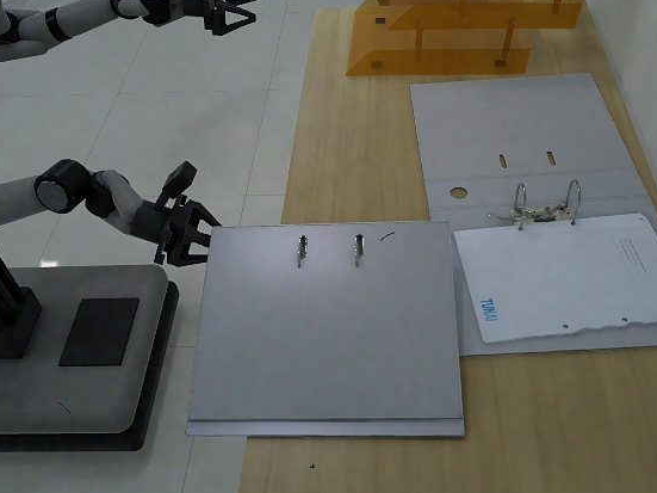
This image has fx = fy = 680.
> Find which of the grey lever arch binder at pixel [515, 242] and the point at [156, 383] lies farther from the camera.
The point at [156, 383].
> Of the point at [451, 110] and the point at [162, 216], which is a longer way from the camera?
The point at [451, 110].
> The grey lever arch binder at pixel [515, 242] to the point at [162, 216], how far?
20.5 in.
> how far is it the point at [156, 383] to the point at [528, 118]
41.9 in.
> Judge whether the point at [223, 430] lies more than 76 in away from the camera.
No.
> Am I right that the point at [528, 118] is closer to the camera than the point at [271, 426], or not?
No.
